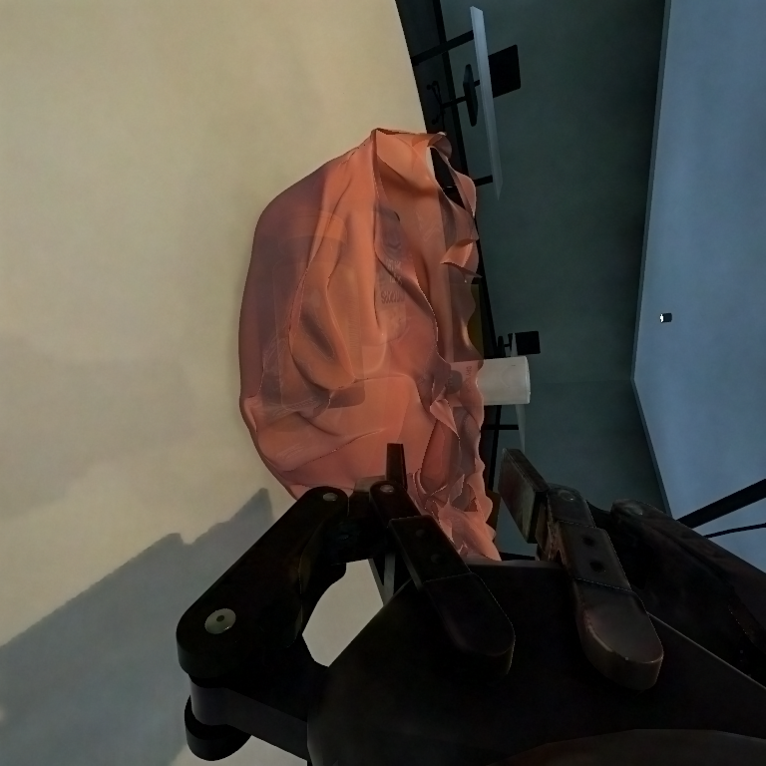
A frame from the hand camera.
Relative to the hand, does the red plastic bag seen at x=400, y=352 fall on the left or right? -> Left
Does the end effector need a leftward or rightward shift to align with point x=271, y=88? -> Left
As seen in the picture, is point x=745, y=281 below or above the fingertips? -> Above
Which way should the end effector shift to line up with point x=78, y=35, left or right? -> Left
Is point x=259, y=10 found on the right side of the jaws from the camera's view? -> No
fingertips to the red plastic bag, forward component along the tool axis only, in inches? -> Roughly 1.4in
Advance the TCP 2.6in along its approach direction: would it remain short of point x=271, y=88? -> Yes
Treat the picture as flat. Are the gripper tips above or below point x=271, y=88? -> Below
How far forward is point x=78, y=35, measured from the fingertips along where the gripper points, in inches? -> Roughly 0.5in
